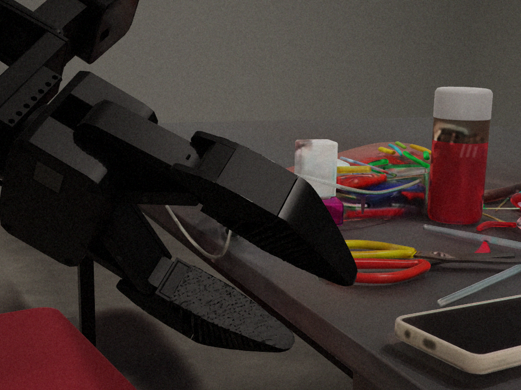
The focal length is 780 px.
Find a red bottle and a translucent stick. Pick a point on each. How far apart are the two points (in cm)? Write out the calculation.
Red bottle: pixel (469, 143), depth ~ 89.6 cm
Translucent stick: pixel (480, 287), depth ~ 67.0 cm
Offset across the image ~ 15.2 cm
Depth offset = 89.6 - 67.0 = 22.6 cm
Straight-line distance = sqrt(offset across the image**2 + depth offset**2) = sqrt(15.2**2 + 22.6**2) = 27.2 cm
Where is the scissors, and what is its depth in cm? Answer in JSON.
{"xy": [404, 251], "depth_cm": 75.3}
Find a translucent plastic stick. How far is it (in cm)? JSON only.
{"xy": [499, 241], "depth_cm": 80.7}
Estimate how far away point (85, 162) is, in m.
0.340
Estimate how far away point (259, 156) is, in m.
0.345
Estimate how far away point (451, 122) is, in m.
0.896
